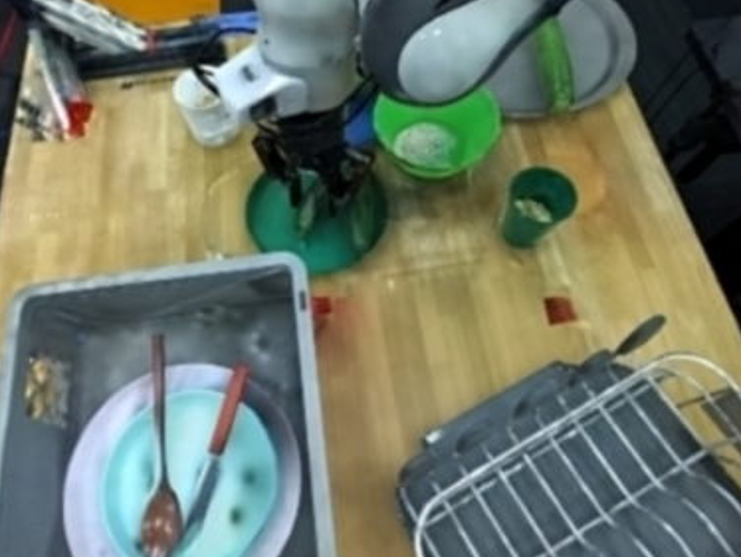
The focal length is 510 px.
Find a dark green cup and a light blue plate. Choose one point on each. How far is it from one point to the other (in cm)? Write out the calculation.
Dark green cup: at (555, 187), depth ~ 60.5 cm
Light blue plate: at (185, 411), depth ~ 56.7 cm
Difference in the image plane ~ 49.6 cm
Depth difference = 60.5 - 56.7 = 3.8 cm
Straight-line distance = sqrt(difference in the image plane**2 + depth difference**2) = sqrt(49.6**2 + 3.8**2) = 49.7 cm
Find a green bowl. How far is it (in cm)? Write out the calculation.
Pixel: (484, 127)
Edge pixels: (378, 139), (498, 129)
Size in the image = sqrt((498 - 378)**2 + (139 - 129)**2) = 120 px
Actual size ~ 15.1 cm
Distance = focal length * actual size / size in the image = 510 * 15.1 / 120 = 64.2 cm
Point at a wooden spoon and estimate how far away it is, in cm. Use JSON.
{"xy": [161, 538], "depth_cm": 51.1}
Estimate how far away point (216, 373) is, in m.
0.571
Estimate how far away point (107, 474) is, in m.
0.531
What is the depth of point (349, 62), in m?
0.452
